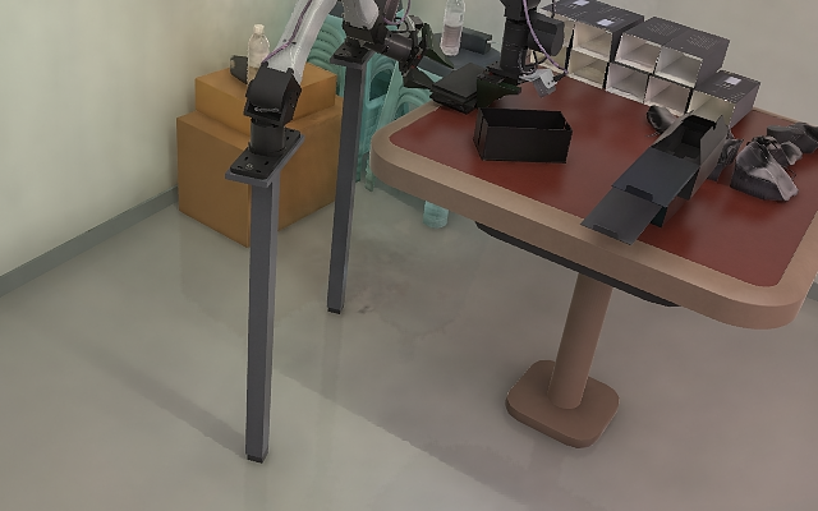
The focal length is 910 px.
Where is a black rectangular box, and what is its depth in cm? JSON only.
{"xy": [524, 133], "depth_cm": 181.9}
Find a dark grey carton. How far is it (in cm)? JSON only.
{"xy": [683, 64], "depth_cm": 222.7}
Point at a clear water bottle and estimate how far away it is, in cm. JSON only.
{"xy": [451, 10], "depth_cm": 286.9}
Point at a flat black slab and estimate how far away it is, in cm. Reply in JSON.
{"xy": [467, 86], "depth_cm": 203.6}
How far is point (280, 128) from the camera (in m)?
1.67
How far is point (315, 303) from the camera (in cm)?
268.4
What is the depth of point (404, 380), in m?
2.44
